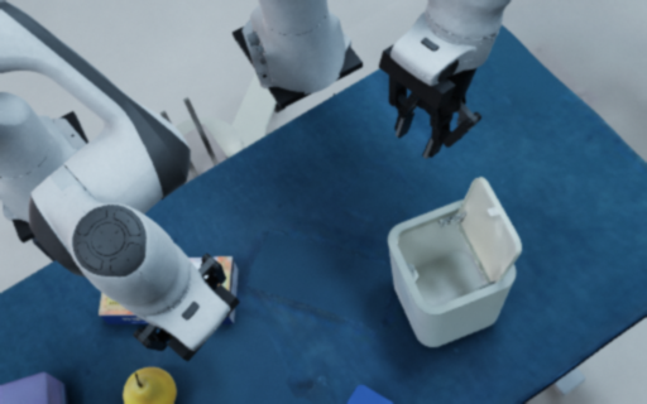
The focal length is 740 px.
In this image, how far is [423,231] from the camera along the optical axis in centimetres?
104.4

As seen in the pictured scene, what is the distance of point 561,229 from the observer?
114.9 cm

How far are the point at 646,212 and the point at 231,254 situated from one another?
657 mm

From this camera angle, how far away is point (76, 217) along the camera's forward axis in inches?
27.87

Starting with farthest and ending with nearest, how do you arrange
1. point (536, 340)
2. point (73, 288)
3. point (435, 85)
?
point (73, 288)
point (536, 340)
point (435, 85)

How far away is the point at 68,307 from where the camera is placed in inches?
46.49

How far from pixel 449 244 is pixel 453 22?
402 millimetres

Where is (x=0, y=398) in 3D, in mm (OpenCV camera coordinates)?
(-458, 279, 1043)

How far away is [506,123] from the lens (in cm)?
125.2

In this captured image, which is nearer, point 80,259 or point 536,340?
point 80,259

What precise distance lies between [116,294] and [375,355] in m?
0.48

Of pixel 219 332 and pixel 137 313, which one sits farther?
pixel 219 332

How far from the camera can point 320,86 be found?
1.31 m

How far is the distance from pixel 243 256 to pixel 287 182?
0.15 metres

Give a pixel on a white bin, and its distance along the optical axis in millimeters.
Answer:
[431, 264], 1139 millimeters

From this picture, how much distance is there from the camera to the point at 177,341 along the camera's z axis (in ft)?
2.72

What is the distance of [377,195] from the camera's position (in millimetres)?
1215

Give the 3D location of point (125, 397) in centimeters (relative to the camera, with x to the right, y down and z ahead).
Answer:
(-27.7, 27.4, 103.1)
